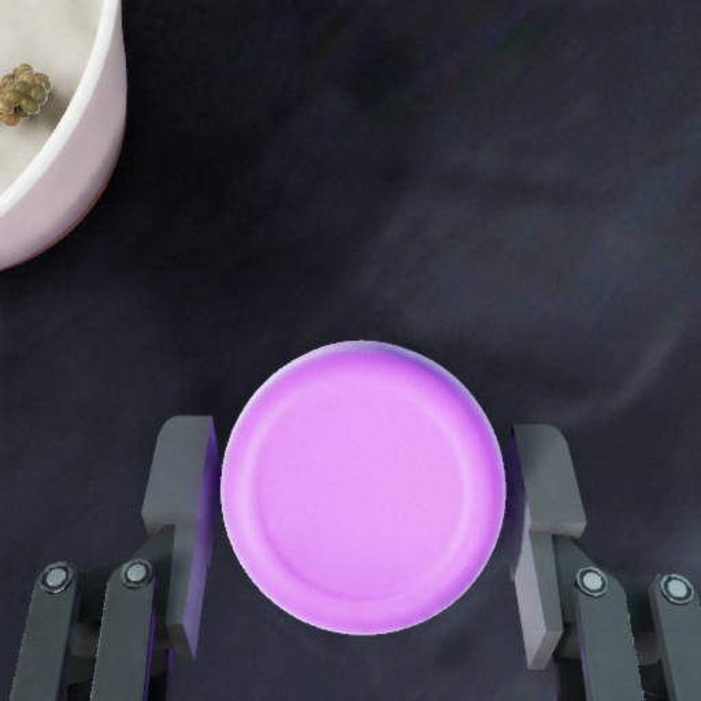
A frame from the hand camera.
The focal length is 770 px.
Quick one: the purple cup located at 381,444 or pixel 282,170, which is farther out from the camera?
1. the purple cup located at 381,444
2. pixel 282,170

2

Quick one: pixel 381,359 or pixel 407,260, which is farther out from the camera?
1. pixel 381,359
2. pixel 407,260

2

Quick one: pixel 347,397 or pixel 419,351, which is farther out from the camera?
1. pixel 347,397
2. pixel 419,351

2

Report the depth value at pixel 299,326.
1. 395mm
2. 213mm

2

